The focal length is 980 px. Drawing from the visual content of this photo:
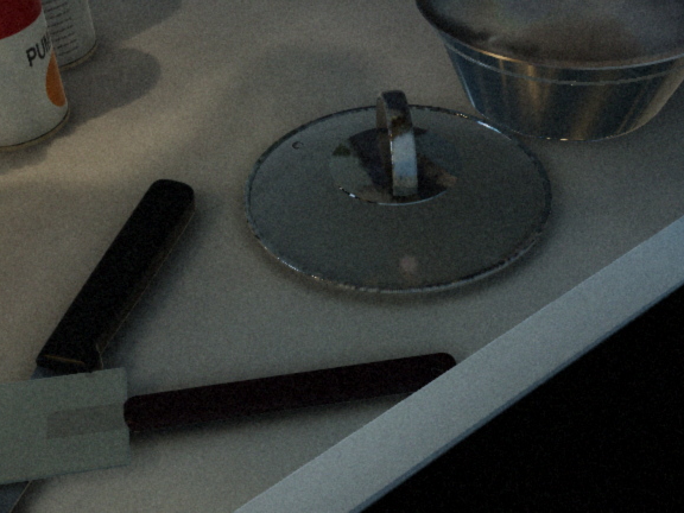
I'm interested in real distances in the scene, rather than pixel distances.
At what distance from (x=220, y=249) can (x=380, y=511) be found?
0.268 metres

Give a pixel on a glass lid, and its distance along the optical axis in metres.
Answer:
(359, 207), 0.525 metres

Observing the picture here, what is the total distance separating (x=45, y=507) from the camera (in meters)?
0.415

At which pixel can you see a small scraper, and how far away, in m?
[21,419], 0.435 m

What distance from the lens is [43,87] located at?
0.610 m

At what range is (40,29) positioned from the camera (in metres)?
0.597

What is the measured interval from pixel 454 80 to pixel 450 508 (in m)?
0.393

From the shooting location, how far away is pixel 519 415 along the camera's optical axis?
1.059ft

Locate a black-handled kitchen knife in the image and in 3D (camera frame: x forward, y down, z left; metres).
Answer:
(168, 200), at (0.545, -0.032, 0.097)

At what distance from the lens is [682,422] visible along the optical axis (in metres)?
0.433

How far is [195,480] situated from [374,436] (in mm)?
142

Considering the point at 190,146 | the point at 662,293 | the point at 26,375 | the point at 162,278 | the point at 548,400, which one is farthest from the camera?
the point at 190,146

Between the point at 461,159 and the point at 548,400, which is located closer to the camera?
the point at 548,400

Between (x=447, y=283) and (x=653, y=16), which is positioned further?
(x=653, y=16)

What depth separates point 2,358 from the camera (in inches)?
18.97

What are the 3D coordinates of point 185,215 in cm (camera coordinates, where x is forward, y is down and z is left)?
(54.6, -2.3, 8.7)

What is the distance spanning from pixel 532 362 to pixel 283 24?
46.4 centimetres

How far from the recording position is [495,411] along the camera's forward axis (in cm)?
31.5

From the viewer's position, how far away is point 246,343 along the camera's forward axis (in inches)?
19.03

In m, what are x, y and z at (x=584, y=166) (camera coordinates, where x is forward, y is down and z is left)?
(0.582, -0.053, -0.142)
